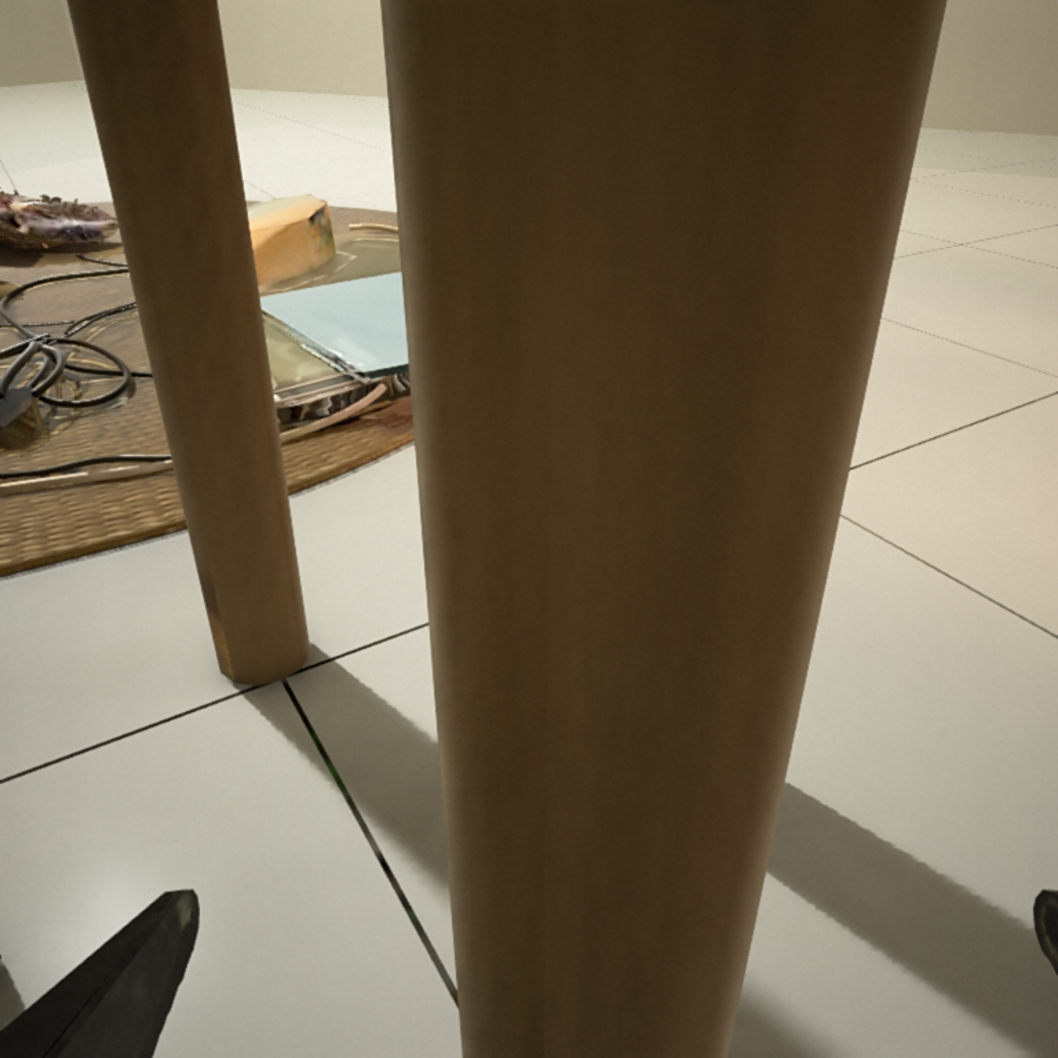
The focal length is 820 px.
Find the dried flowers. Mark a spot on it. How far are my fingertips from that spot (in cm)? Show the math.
Where the fingertips would meet: at (607, 841), depth ≈ 11.0 cm
Dried flowers: at (50, 218), depth ≈ 121.0 cm
Ahead = object depth − fingertip depth = 121.0 − 11.0 = 110.0 cm
Right of the fingertips ≈ -71.5 cm
Down from the fingertips ≈ -49.8 cm
Straight-line distance = √(ahead² + right² + down²) = √(110.0² + (-71.5)² + (-49.8)²) = 140.3 cm
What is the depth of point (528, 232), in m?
0.074
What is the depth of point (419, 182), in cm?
8.2
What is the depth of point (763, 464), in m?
0.084
